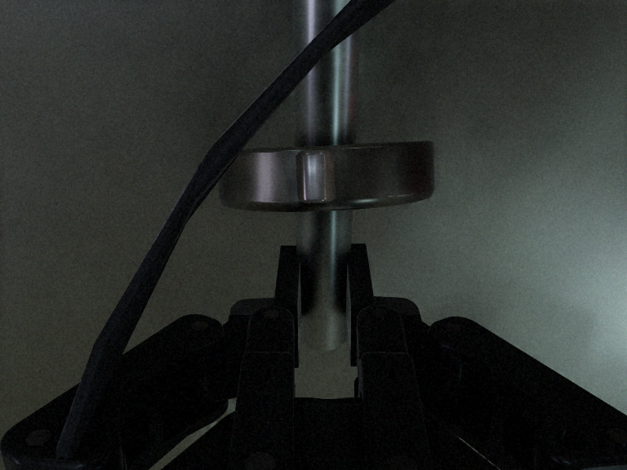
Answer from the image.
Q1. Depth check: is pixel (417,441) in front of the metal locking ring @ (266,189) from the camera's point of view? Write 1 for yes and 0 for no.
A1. 1

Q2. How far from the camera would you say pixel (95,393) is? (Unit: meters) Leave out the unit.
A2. 0.124

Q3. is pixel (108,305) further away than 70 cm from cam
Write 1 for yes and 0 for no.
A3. 0

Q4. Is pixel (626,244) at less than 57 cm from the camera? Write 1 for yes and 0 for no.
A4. 1

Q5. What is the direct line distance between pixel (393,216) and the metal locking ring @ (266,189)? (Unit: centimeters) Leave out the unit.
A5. 14.3

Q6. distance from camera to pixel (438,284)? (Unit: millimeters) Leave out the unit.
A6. 323

